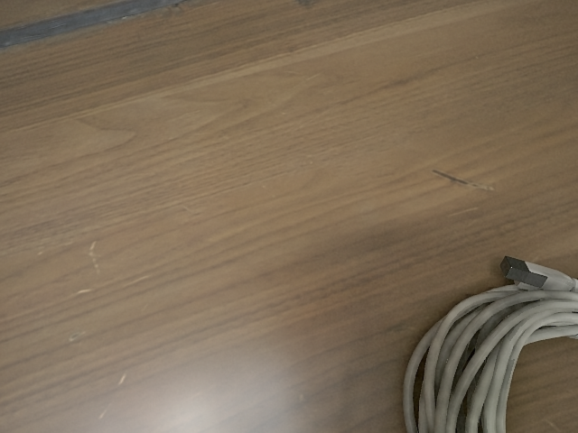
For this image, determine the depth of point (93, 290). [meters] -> 0.215 meters.
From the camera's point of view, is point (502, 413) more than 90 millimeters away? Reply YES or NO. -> YES.
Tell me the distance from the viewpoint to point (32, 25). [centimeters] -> 27.1 centimeters.
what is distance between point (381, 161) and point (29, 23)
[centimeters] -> 26.5 centimeters.
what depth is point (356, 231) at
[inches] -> 8.9 inches.
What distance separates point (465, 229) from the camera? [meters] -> 0.228 meters.
